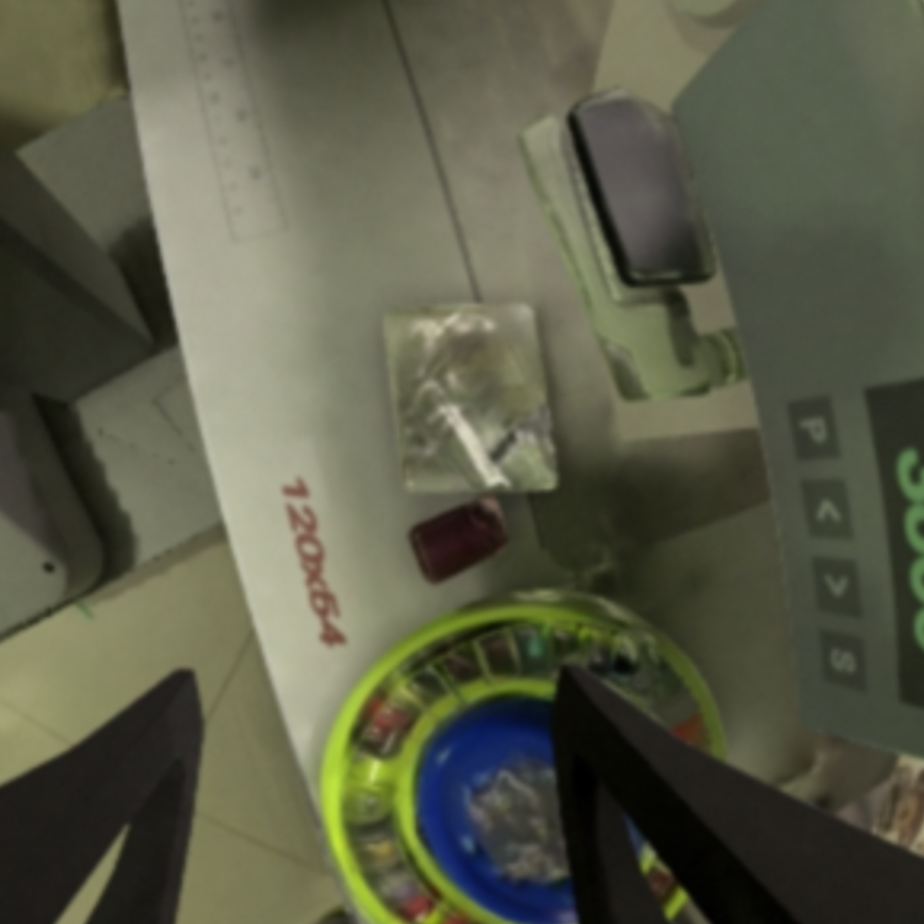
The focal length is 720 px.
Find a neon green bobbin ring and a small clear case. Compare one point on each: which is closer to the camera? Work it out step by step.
Neon green bobbin ring: at (369, 839), depth ≈ 21.8 cm
Small clear case: at (487, 382), depth ≈ 24.5 cm
Comparison: 21.8 < 24.5
Closer: neon green bobbin ring
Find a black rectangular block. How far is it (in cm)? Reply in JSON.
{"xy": [625, 266], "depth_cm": 14.2}
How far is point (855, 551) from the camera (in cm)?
11.7
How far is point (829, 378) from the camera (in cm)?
11.8
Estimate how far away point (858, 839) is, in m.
0.048
